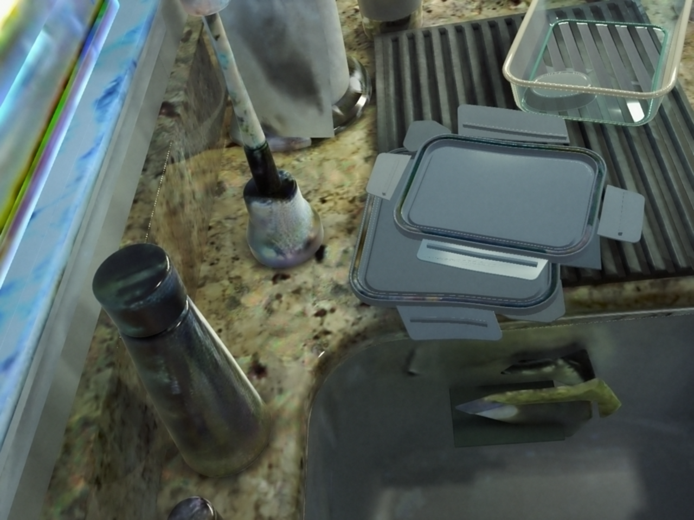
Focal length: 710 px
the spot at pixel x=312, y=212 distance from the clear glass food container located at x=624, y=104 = 0.308 metres.
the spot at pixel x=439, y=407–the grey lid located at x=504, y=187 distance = 0.225 metres.
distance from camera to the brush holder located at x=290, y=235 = 0.642 metres.
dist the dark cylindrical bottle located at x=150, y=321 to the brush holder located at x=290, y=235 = 0.241 metres.
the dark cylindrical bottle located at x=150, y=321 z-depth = 0.417 metres.
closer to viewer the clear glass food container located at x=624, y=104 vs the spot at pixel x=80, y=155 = The spot at pixel x=80, y=155.
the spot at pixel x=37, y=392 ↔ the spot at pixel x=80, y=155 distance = 0.171 metres.
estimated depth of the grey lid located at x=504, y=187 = 0.634 metres.
